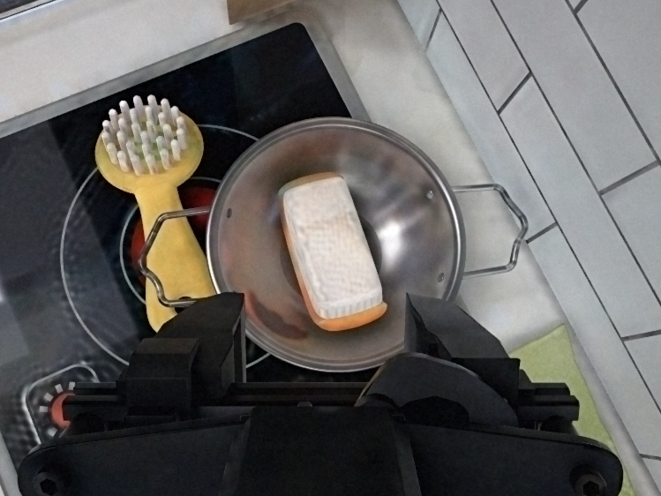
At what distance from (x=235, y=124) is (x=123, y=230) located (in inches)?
2.57

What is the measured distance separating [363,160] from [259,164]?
1.70 inches

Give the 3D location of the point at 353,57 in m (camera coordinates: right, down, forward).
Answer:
(0.010, -0.086, 0.329)

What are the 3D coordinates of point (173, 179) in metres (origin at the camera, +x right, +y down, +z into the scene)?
(-0.062, -0.027, 0.289)

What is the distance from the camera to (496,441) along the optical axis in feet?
0.40

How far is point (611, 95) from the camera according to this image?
0.22m

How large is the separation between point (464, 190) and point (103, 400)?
0.594 ft

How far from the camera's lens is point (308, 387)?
0.477 feet

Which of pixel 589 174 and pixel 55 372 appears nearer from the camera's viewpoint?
pixel 589 174

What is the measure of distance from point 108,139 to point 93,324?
0.241 ft

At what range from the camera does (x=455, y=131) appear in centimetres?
32.6

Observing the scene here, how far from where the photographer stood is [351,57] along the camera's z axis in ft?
1.08

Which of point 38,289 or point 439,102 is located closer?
point 38,289

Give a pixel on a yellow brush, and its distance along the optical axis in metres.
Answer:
(168,136), 0.289 metres

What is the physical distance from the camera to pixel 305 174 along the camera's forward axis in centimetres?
30.3

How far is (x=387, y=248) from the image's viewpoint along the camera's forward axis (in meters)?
0.30

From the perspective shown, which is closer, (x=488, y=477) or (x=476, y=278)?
(x=488, y=477)

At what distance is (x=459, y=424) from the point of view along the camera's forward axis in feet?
0.40
